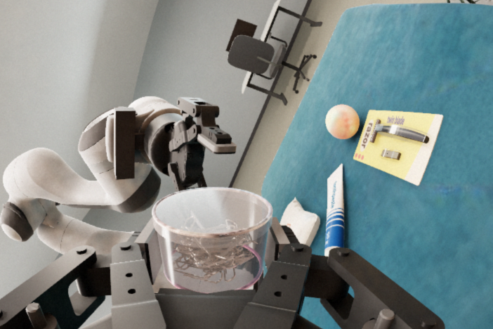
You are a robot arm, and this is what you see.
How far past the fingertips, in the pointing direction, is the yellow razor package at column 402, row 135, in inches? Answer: Still 6.5 inches.
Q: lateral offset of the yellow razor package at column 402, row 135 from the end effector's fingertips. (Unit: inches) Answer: Close to 9.4 inches right.
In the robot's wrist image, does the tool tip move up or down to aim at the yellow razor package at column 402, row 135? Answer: Direction: up.
